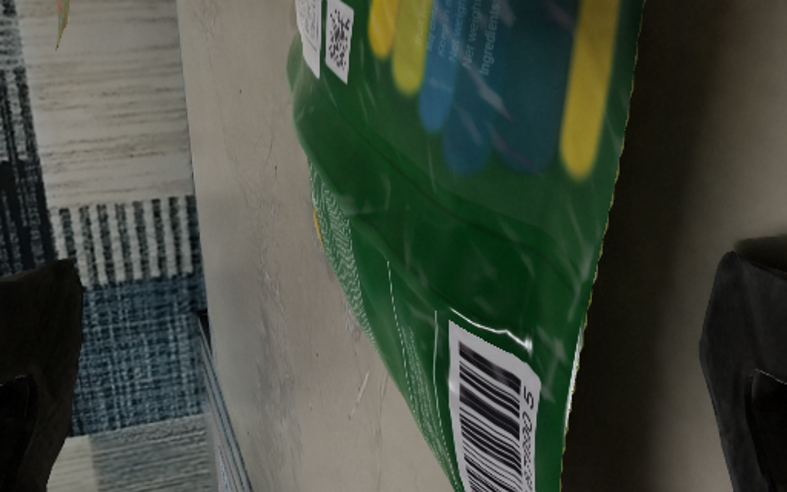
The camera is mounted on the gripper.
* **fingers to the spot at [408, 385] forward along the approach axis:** 3.9 cm
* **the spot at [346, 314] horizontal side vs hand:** left
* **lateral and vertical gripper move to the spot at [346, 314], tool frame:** left 1.4 cm and down 9.4 cm
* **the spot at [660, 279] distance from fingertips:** 3.8 cm
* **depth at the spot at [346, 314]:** 28.1 cm
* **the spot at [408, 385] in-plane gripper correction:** right 0.3 cm and down 3.9 cm
